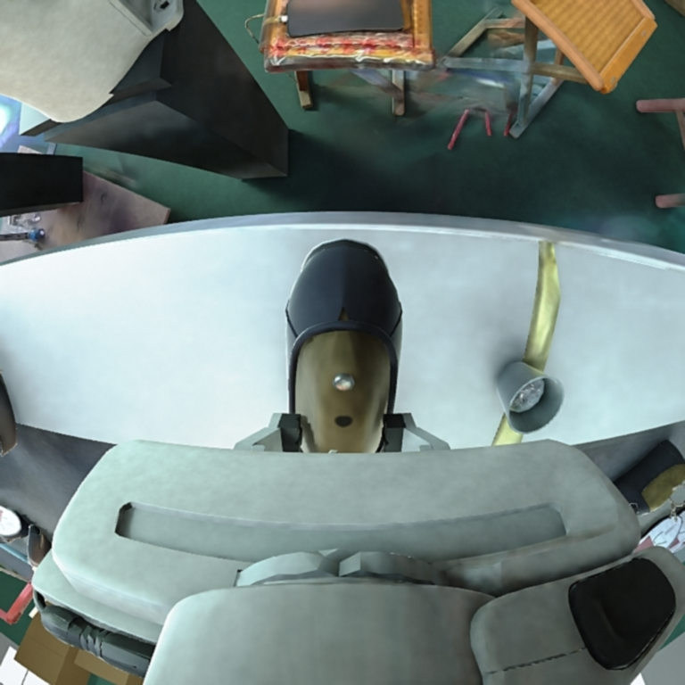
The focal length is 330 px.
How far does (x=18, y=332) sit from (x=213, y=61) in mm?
384

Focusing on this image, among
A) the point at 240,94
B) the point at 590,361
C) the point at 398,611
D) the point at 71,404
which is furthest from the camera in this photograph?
the point at 240,94

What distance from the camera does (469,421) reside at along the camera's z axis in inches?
11.56

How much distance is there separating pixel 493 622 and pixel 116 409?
1.205 ft

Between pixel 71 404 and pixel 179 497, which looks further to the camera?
pixel 71 404

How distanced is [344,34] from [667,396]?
0.673m

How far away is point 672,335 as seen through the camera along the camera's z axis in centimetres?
26.0

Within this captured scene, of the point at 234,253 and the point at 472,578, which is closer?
the point at 472,578

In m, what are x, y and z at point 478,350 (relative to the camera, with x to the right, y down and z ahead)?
(0.115, 0.007, 0.266)

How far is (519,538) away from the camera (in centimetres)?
7.8

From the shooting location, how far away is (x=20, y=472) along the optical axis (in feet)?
1.341

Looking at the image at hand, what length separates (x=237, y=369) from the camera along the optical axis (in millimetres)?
273

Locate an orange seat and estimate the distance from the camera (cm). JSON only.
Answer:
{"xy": [415, 45], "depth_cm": 34.3}

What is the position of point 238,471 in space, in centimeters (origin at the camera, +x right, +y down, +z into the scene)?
(-3.7, 4.5, 10.8)

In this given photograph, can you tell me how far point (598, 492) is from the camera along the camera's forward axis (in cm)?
8.0

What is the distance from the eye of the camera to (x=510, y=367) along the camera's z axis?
26.4 cm

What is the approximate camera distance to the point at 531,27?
1.195ft

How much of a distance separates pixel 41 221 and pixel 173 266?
104.3cm
